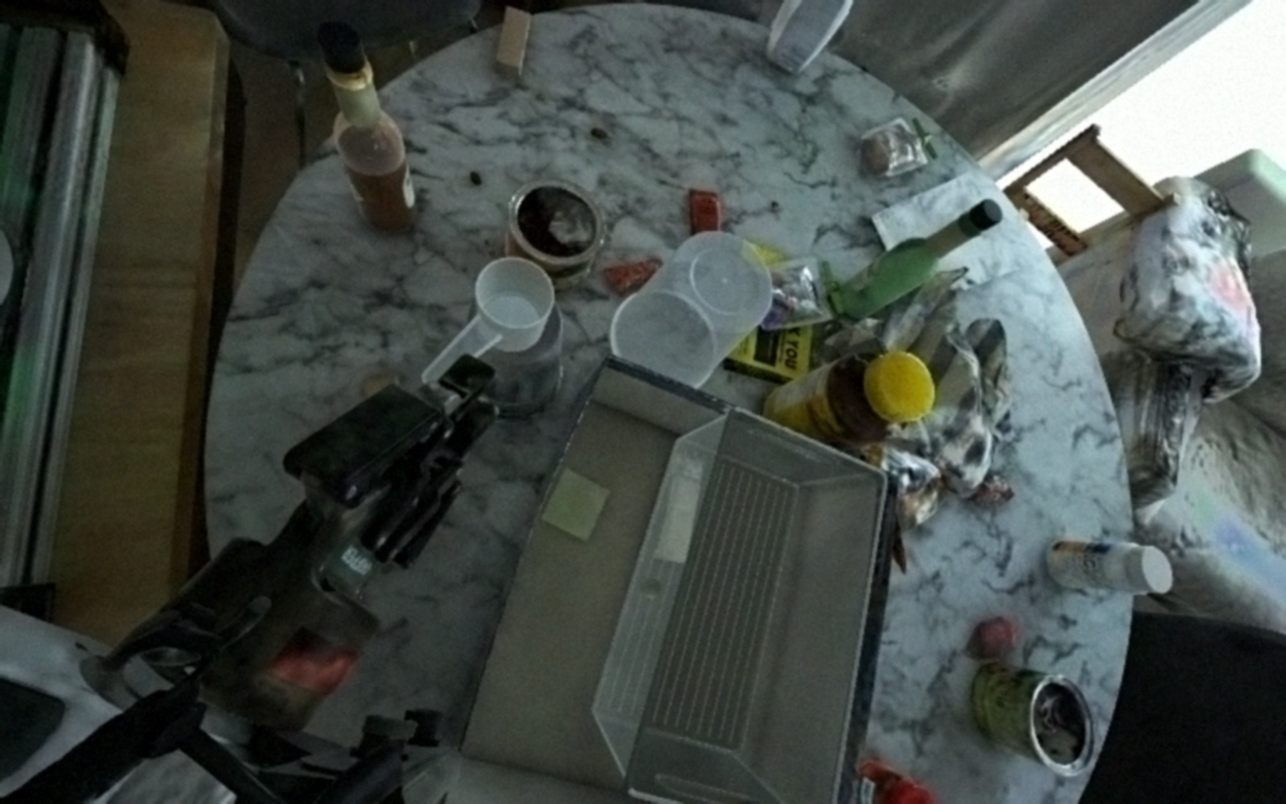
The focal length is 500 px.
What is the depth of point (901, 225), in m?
0.639
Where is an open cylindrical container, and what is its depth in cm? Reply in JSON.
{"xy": [550, 213], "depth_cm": 48.8}
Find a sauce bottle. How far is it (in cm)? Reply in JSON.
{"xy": [384, 205], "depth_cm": 41.4}
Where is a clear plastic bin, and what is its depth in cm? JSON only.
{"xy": [734, 503], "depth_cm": 49.1}
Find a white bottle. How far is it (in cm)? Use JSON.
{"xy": [1111, 572], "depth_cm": 53.7}
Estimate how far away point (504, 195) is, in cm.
49.9
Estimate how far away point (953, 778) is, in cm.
50.0
